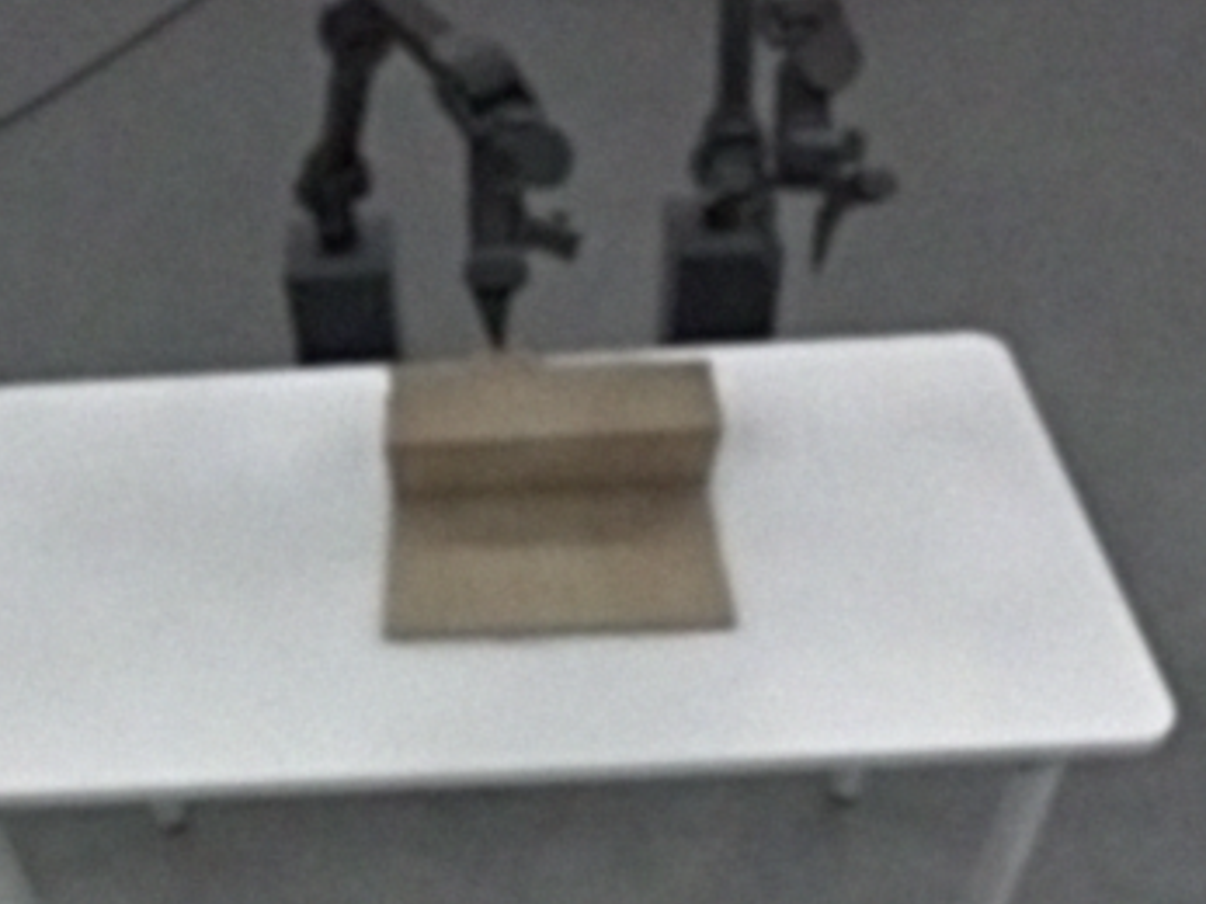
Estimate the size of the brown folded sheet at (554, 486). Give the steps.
Real size ≈ 33.4 cm
Edge pixels: (389, 492), (712, 482)
Size in the image = √((712 - 389)² + (492 - 482)²) = 323 px
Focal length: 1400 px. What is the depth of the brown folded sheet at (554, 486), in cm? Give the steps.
Distance from the camera = focal length · real size / size in the image = 1400 · 33.4 / 323 = 144.8 cm
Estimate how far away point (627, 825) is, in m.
2.142
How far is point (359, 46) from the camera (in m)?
1.493
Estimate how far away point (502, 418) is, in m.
1.387
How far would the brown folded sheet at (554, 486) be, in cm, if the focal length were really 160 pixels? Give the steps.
Distance from the camera = focal length · real size / size in the image = 160 · 33.4 / 323 = 16.5 cm
